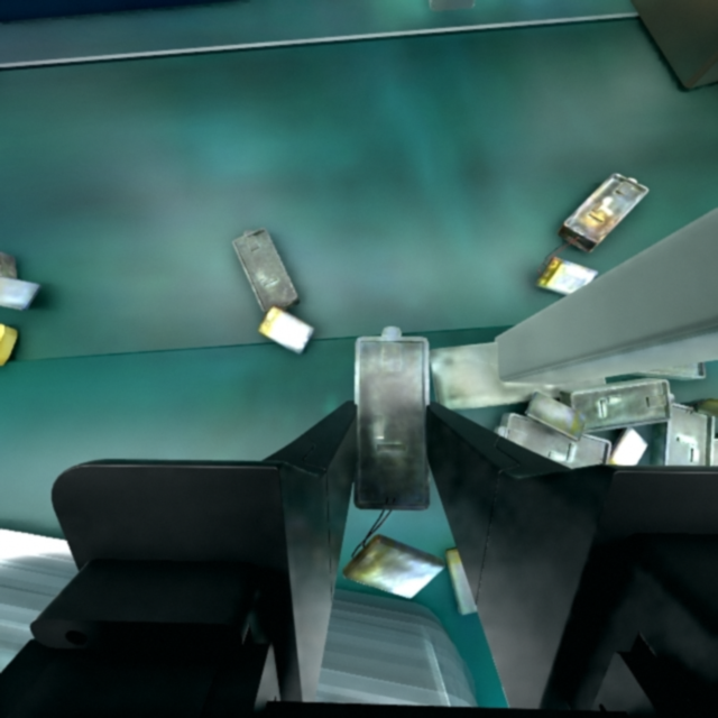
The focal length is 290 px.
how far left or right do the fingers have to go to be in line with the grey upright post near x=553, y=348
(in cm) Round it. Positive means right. +8
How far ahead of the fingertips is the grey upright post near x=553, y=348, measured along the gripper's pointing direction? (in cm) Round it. 3
